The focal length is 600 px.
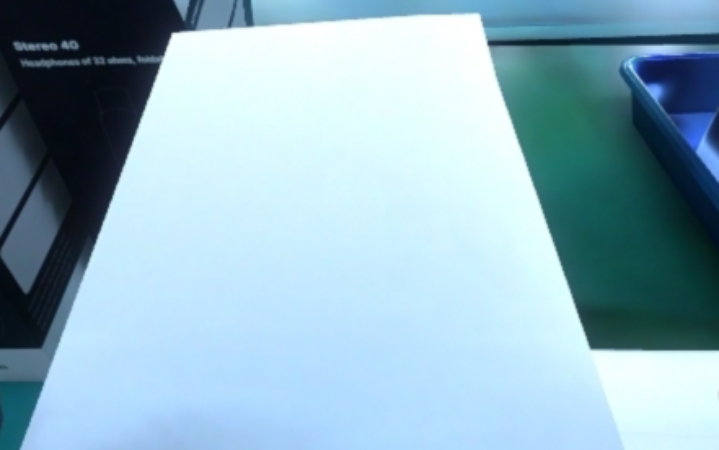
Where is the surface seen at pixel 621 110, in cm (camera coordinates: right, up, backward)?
(28.3, 12.4, -64.6)

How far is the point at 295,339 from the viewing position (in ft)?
0.308

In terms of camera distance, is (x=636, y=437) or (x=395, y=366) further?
(x=636, y=437)

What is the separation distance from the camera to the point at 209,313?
0.098m

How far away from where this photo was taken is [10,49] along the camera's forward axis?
0.305m

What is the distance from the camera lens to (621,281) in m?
0.486

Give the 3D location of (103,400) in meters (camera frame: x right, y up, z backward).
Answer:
(-0.037, -0.026, -0.089)

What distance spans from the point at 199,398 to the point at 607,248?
482 millimetres

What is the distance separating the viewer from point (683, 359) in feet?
1.285

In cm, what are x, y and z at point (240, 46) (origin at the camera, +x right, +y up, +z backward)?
(-3.1, 4.6, -15.5)

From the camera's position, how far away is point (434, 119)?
0.130 m

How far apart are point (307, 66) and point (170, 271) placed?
6.6 cm

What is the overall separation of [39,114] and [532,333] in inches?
12.88

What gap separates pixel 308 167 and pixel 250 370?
0.046 m

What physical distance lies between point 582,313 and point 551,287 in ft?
1.296

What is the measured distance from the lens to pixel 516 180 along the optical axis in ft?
0.383

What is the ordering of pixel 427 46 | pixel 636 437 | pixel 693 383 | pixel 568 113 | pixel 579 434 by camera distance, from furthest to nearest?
pixel 568 113 > pixel 693 383 > pixel 636 437 > pixel 427 46 > pixel 579 434

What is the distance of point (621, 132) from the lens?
619mm

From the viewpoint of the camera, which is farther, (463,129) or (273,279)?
(463,129)

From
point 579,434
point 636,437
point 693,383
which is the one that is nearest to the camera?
point 579,434

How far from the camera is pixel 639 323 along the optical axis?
18.06 inches

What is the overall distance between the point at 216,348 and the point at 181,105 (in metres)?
0.067
